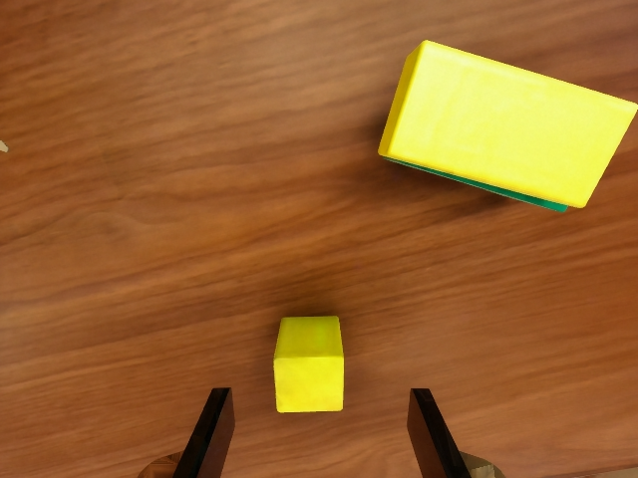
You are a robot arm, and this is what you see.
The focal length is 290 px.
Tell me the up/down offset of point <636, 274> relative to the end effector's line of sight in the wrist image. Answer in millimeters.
up: 44mm
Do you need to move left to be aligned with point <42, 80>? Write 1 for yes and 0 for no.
1
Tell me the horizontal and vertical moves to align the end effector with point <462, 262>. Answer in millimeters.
right: 67mm; up: 50mm
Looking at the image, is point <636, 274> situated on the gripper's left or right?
right
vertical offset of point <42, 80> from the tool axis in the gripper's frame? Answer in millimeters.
up: 127mm
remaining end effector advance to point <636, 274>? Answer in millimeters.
25mm
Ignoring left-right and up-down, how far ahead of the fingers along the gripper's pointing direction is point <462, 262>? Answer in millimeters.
25mm
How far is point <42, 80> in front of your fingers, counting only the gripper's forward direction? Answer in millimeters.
23mm
